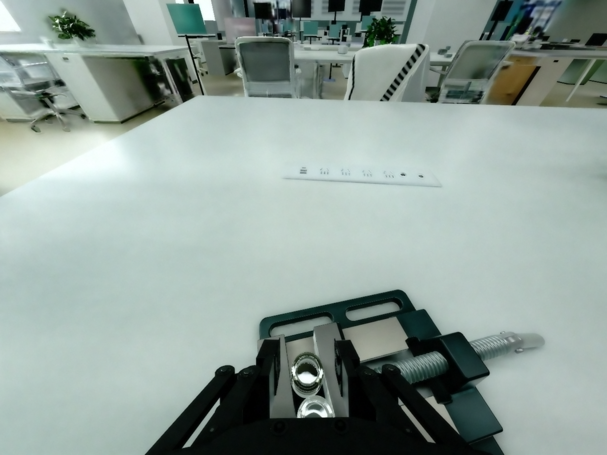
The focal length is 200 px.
**Question:** Is distance camera to the point at (222,292) smaller than 100 mm? True or false?
**Answer:** False

**Question:** Looking at this photo, is the point at (317,197) farther from the camera than the clear glass vial at (310,384)? True or false?
**Answer:** True

**Question:** Depth reading at the point at (539,241)?
**Answer:** The depth is 271 mm.

**Question:** What distance separates the point at (105,399) from the camera?
**Answer:** It's 151 mm away.

**Question:** Report the depth value at the white power socket strip at (308,168).
**Answer:** Its depth is about 404 mm.

**Question:** Along the viewing direction, how far away is the point at (462,332)?
**Answer:** The point at (462,332) sits about 188 mm away.

**Question:** The point at (480,111) — depth?
**Answer:** Approximately 720 mm.

